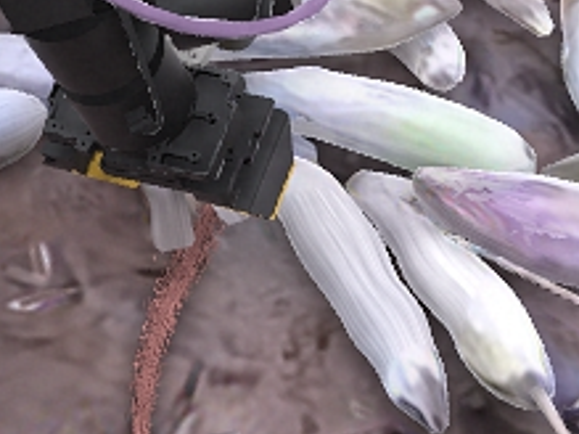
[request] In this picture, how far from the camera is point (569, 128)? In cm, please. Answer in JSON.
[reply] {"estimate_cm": 115.3}
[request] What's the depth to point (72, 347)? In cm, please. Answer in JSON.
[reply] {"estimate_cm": 104.1}
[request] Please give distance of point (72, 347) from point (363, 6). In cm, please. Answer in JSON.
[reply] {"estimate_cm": 28.8}
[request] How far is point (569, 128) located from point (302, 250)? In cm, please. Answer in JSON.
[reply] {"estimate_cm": 22.4}
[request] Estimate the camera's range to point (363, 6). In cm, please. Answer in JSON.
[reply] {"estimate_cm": 108.8}
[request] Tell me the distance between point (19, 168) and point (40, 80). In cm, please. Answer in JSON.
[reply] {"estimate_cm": 6.3}
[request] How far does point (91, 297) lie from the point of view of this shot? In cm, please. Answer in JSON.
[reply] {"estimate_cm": 106.3}
